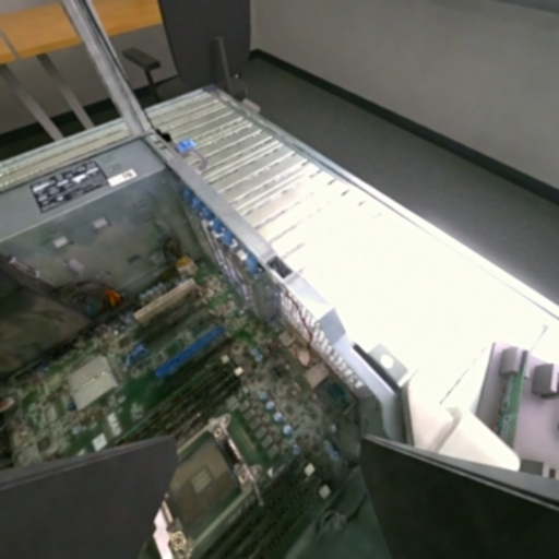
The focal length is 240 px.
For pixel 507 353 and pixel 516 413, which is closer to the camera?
pixel 516 413

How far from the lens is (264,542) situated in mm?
212

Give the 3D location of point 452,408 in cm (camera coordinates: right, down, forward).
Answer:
(10.3, 7.7, 14.4)

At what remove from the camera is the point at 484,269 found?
1.248ft

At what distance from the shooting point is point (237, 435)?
253 mm

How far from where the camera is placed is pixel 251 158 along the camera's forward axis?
53.1 centimetres

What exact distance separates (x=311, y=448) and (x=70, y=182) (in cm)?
36.1

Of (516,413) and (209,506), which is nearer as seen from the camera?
(209,506)

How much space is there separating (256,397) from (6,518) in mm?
259

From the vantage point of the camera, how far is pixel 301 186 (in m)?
0.48

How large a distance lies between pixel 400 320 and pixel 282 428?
21.2 cm

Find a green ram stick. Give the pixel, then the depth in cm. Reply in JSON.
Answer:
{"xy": [511, 392], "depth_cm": 26.7}

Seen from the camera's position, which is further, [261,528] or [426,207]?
[426,207]

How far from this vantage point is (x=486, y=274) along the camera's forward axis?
1.220 feet

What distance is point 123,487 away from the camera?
0.178 ft

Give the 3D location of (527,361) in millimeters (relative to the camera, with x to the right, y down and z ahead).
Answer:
(286, 95, 277)

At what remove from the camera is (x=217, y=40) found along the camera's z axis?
1.13 metres

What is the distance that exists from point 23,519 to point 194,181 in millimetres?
237
